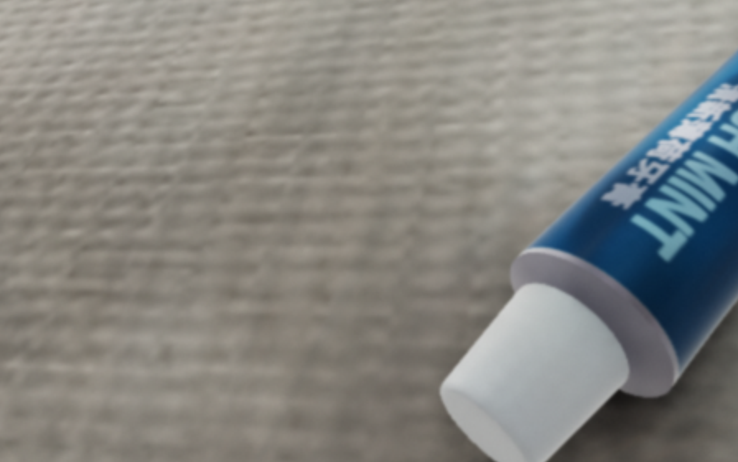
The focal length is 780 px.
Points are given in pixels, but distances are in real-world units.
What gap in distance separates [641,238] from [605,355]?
2.2 cm

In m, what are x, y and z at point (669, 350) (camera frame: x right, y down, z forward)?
(0.053, 0.021, 0.135)

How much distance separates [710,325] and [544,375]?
3.5 centimetres

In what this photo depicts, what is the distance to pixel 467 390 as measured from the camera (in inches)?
5.32

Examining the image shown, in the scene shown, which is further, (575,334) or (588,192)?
(588,192)

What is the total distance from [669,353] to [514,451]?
32mm

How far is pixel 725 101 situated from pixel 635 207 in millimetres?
38

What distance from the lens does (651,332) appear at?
5.28 inches

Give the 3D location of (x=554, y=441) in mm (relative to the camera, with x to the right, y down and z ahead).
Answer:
(32, 37, 135)

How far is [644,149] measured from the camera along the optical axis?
158 mm

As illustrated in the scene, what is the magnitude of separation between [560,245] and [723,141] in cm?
4.1

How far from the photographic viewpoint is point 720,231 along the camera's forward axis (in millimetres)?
142

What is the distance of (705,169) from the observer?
5.82 inches

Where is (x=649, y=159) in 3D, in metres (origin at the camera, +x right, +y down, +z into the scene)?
(0.056, -0.014, 0.154)

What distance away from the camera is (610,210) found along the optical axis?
146 mm

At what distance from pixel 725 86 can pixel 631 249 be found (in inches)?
2.11

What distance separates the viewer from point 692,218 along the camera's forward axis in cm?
14.2

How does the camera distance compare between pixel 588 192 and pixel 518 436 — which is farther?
pixel 588 192

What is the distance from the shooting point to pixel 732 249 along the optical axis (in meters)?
0.143

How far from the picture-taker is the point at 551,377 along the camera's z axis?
0.134m
